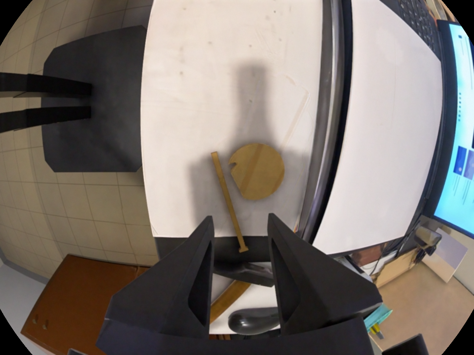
What planar nudge makes the fingers point straight at the hammer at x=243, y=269 (centimeters)? Use a full sentence.
Getting the TCP in line with the hammer takes 0.6 cm to the right and 10.6 cm down.
Is the TCP nearer the white paper sheet at x=363, y=193 or the thin wooden stick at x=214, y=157? Use a full sentence.
Checking the white paper sheet at x=363, y=193 against the thin wooden stick, the one nearer my gripper is the thin wooden stick.
From the wrist cam's point of view, where is the spot at x=246, y=286 relative to the gripper's aim, horizontally and vertically (centimeters)? Use a full sentence.
Aiming the tool tip at the spot at x=246, y=286 without moving forward requires 0.9 cm to the right and 13.5 cm down.
